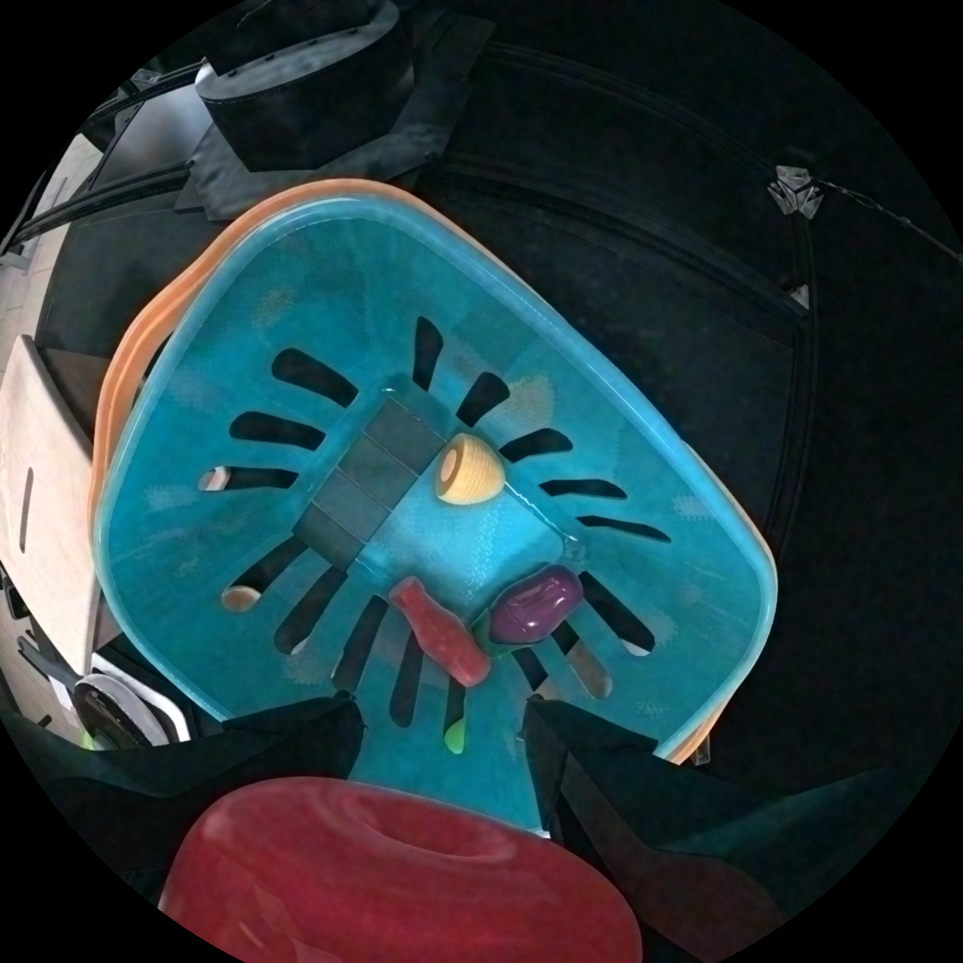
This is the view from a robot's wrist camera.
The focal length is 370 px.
Which way is the purple eggplant from the gripper, left or right?
right

The purple eggplant — depth? Measure in centimeters. No need to be exact. Digits only.
20

